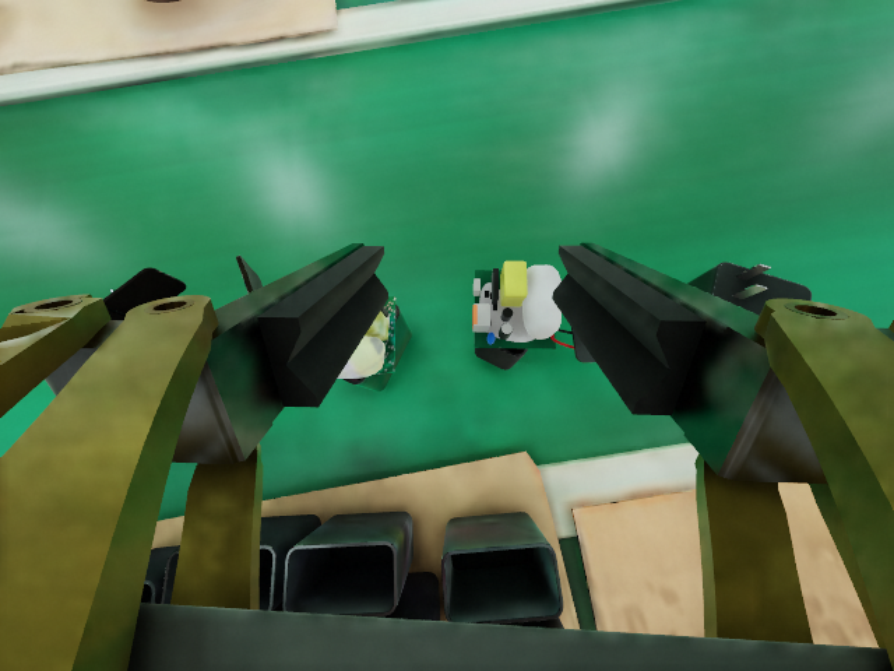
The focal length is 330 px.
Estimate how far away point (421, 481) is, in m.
0.21
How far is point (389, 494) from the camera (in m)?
0.21
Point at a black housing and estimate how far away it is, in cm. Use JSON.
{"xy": [354, 572], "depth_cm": 18.8}
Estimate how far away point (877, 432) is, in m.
0.02
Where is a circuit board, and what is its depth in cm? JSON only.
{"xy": [530, 325], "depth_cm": 17.3}
